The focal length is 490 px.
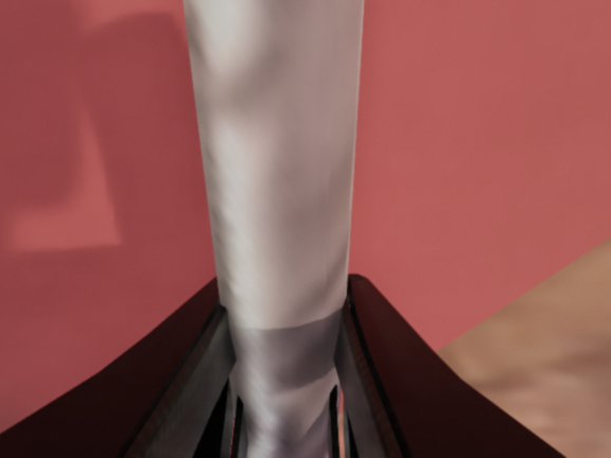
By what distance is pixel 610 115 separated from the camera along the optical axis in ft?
0.309

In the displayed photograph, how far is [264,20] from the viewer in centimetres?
4.1

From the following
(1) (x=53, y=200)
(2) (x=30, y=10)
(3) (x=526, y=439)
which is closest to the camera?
(3) (x=526, y=439)

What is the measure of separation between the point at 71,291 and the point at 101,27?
68 millimetres

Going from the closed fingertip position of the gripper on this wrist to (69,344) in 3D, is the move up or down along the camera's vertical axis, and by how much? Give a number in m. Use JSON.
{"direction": "down", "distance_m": 0.019}

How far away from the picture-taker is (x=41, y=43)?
9.1cm

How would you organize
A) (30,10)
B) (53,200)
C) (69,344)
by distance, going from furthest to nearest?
(69,344) > (53,200) > (30,10)

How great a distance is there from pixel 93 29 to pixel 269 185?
2.42 inches

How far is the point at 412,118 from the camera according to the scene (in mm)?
96

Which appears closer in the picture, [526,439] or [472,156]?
[526,439]

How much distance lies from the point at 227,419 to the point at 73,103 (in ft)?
0.223

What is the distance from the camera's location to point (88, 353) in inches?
5.45

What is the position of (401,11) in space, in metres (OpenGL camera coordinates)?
(0.017, 0.038, -0.085)

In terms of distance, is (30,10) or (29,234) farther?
(29,234)

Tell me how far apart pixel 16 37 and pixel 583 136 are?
4.32 inches

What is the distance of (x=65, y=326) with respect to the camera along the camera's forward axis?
133mm

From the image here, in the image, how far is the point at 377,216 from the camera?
10.9cm

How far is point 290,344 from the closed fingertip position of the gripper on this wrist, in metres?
0.019

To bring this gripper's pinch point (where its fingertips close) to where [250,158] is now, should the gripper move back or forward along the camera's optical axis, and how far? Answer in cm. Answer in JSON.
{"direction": "back", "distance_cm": 3.3}

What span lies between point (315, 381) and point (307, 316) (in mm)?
13

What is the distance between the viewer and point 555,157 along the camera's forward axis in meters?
0.099

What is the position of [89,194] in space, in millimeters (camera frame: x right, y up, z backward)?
(-48, 8, -109)

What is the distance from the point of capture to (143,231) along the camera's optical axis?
114 millimetres

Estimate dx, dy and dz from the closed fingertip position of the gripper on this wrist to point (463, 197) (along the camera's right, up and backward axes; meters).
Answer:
(0.037, 0.020, -0.024)

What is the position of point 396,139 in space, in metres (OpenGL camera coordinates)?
(0.018, 0.018, -0.099)

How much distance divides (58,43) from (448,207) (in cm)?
8.4

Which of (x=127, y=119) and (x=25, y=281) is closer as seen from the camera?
(x=127, y=119)
